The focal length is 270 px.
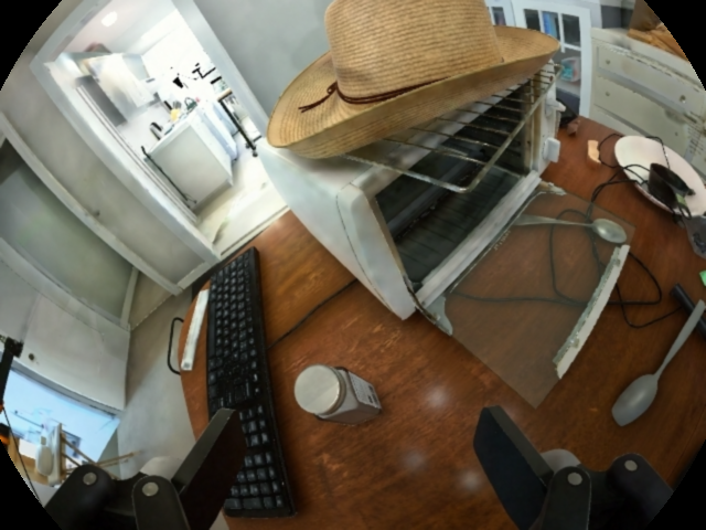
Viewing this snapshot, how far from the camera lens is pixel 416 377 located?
0.917 feet

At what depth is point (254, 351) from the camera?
0.351 meters

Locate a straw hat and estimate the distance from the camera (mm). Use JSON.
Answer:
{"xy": [330, 116], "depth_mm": 236}

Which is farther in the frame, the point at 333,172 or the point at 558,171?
the point at 558,171

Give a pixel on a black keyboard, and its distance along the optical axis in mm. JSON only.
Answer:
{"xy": [244, 373], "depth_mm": 338}

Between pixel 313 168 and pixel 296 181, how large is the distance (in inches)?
1.35

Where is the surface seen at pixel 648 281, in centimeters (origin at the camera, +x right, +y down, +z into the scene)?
(38.6, 2.1, 20.2)

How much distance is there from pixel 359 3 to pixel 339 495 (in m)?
0.446

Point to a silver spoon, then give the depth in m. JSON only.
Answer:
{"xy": [628, 400], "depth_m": 0.148}

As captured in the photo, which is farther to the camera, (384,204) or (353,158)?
(384,204)

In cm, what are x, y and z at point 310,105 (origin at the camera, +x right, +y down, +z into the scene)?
(-4.5, -16.8, 24.9)

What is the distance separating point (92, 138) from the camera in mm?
963

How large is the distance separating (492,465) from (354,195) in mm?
157

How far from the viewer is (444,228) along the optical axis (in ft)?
1.137

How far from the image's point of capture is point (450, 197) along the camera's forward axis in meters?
0.373

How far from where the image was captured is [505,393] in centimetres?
23.0

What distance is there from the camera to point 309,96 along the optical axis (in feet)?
0.840

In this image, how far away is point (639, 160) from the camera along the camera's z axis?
0.279m

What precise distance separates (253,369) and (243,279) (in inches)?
6.81

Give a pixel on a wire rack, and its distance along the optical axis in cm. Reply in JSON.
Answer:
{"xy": [455, 189], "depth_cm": 13.4}

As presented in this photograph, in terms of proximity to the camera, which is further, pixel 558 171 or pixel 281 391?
pixel 558 171
